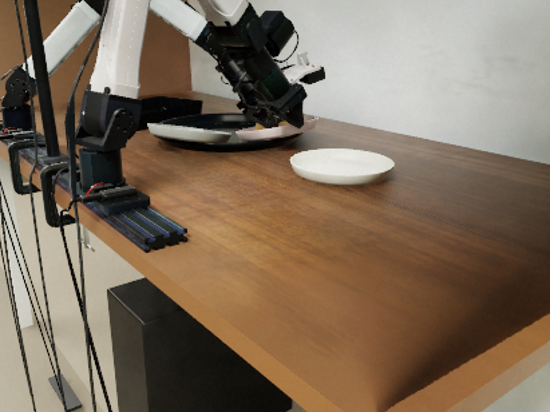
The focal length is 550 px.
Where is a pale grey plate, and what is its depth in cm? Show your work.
Location: (167, 130)
Opposite edges: (148, 129), (228, 139)
Size in pixels = sqrt((228 - 148)**2 + (139 - 129)**2) = 81 px
Actual size ~ 17.0 cm
Distance from the camera = focal length * actual size / size in pixels = 550 * 17.0 / 81 = 115.4 cm
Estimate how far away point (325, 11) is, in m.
1.432
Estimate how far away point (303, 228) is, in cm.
74.6
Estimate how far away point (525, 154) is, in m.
1.069
